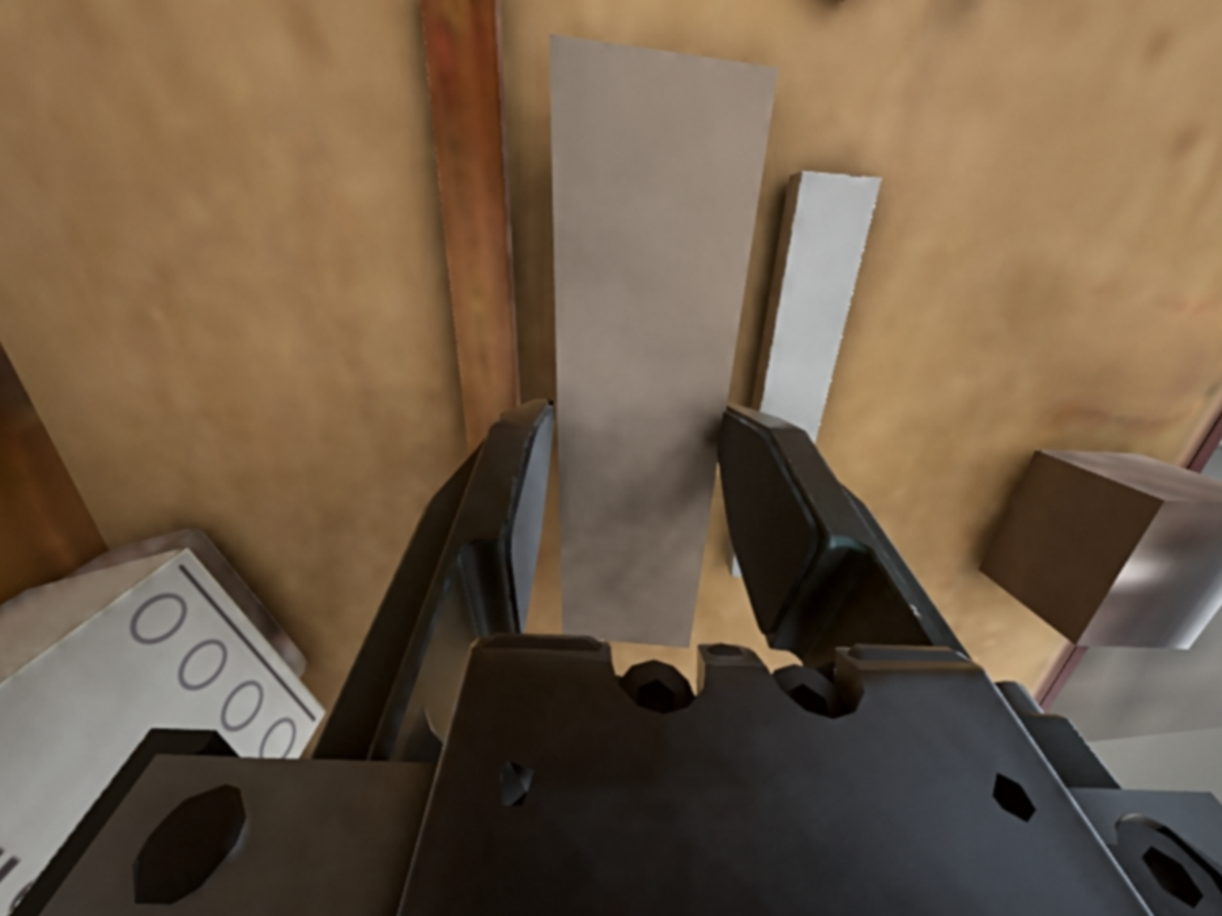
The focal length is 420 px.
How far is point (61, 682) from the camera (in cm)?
9.7
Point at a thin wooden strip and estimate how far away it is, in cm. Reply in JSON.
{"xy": [474, 68], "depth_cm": 9.5}
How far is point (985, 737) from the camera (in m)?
0.02
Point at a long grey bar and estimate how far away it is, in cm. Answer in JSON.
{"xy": [819, 218], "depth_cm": 10.7}
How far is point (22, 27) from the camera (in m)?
0.10
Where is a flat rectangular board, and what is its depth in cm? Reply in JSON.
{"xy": [662, 210], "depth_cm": 8.3}
